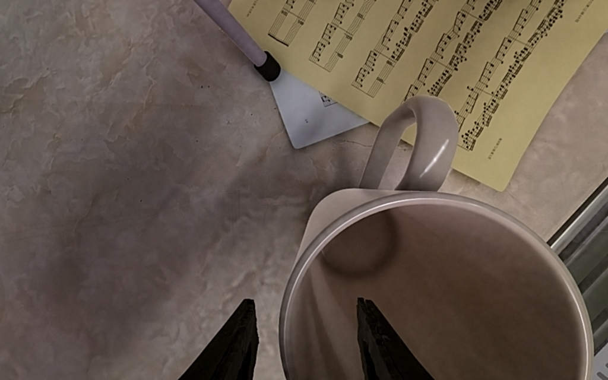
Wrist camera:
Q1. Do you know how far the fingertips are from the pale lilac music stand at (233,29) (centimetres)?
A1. roughly 18.7 cm

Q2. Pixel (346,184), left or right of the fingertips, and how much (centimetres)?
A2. right: 3.6 cm

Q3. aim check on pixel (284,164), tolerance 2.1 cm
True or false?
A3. false

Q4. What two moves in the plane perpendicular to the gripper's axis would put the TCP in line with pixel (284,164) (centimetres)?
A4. left: 2.5 cm, up: 2.3 cm

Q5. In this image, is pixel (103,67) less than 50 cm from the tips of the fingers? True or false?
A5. true

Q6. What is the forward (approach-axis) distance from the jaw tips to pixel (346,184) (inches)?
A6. roughly 4.9 in

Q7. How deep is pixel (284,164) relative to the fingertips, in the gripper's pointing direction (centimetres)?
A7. roughly 13.4 cm

